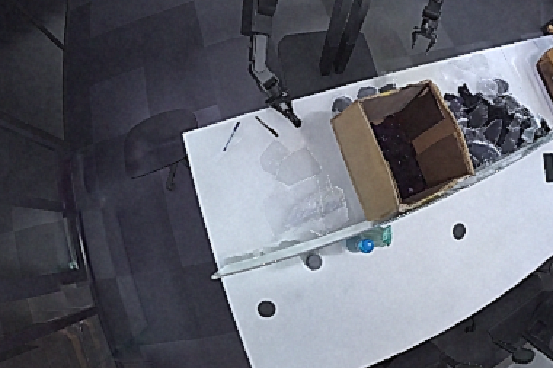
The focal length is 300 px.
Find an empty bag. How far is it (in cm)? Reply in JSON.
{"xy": [328, 214], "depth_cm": 105.8}
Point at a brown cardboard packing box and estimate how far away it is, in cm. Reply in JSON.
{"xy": [428, 137], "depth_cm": 108.4}
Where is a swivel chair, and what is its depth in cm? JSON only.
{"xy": [166, 149], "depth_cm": 152.7}
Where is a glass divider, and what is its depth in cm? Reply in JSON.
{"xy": [237, 271], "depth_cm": 82.3}
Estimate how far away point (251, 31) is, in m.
1.093
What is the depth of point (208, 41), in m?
2.247
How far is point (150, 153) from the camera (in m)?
1.524
